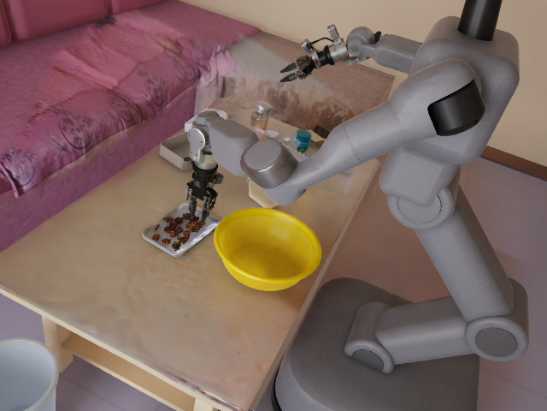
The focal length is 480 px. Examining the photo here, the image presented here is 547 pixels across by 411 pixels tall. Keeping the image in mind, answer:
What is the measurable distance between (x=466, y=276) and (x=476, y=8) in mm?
619

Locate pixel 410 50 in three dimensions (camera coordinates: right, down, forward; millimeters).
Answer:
(439, -496, 1549)

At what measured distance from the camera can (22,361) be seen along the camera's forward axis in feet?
4.39

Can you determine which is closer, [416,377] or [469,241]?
[469,241]

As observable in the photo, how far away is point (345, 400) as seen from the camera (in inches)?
53.90

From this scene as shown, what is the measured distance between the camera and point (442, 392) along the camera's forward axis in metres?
1.45

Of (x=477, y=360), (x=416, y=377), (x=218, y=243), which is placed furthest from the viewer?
(x=477, y=360)

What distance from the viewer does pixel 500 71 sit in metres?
0.89

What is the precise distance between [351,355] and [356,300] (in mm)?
239

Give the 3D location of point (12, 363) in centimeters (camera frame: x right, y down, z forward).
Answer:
(-71.9, 43.4, 133.3)

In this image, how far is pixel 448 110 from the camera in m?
0.84

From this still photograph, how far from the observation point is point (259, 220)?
142.9 cm

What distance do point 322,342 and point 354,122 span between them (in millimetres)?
837

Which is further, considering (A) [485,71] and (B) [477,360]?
(B) [477,360]

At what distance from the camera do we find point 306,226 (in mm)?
1394

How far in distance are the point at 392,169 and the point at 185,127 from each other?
1.00m

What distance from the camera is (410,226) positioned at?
1.18 metres
